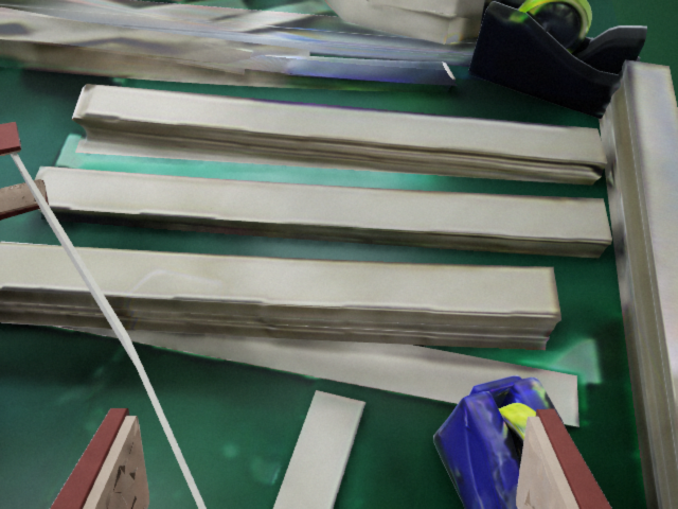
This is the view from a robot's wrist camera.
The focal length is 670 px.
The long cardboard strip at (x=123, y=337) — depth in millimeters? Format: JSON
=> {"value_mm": 362}
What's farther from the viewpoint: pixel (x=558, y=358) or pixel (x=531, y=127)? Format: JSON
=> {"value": "pixel (x=531, y=127)"}
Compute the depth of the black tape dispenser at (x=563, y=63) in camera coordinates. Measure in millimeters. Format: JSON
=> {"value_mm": 817}
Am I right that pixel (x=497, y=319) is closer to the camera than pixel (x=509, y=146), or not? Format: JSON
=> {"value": true}
